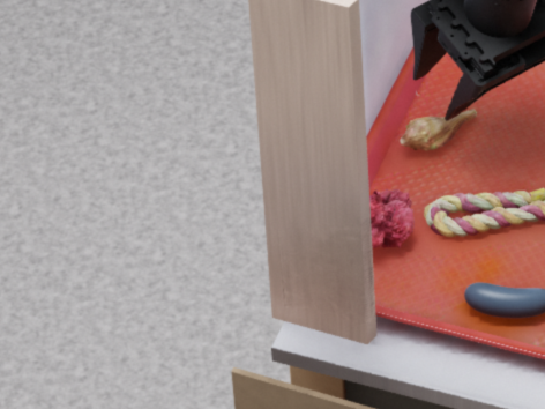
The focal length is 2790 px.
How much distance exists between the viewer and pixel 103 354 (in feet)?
10.750

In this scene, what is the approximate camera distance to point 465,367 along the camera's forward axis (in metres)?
2.263

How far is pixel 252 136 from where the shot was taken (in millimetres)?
3517

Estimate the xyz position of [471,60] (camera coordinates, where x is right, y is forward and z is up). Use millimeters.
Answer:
(165, 2303, 119)

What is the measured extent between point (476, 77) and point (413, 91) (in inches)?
7.06

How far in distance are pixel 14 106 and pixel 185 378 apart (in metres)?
0.520

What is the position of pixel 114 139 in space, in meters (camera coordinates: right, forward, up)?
(-0.199, 3.526, 0.082)

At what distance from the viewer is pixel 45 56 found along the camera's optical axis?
3640 mm

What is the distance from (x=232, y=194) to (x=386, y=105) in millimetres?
1012

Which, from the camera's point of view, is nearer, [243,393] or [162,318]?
[243,393]

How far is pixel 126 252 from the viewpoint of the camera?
11.117 ft

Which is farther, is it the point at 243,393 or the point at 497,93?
the point at 497,93

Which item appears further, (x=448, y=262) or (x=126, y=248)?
(x=126, y=248)

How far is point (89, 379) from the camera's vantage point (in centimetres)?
325.0

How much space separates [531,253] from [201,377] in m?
0.968

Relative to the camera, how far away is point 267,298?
3324mm

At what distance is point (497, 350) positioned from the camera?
2274mm
